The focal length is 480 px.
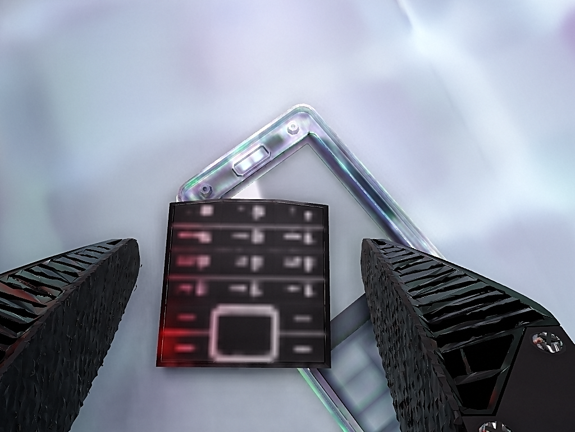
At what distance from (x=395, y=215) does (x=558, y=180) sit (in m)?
0.057

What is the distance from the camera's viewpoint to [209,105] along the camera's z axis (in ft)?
0.545

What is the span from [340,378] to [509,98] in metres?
0.112

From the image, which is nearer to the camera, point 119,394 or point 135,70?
point 119,394

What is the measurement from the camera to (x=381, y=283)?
0.110 metres

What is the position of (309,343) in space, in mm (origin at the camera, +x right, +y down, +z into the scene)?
(6, 36, 136)

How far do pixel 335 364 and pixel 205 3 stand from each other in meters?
0.136

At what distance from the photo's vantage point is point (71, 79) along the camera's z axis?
0.552 ft

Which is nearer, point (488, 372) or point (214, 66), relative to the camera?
point (488, 372)

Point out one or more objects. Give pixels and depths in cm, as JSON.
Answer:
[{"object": "keypad", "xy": [242, 260], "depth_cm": 14.3}]

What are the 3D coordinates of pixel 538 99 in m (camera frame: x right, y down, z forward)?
(0.088, -0.041, 0.167)

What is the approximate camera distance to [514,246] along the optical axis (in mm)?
153

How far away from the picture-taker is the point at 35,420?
84mm

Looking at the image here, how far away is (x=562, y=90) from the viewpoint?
16.7 cm

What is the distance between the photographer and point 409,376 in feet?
0.296

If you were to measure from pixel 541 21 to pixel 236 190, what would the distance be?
0.420 ft

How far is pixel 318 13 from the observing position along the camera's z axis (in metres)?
0.177
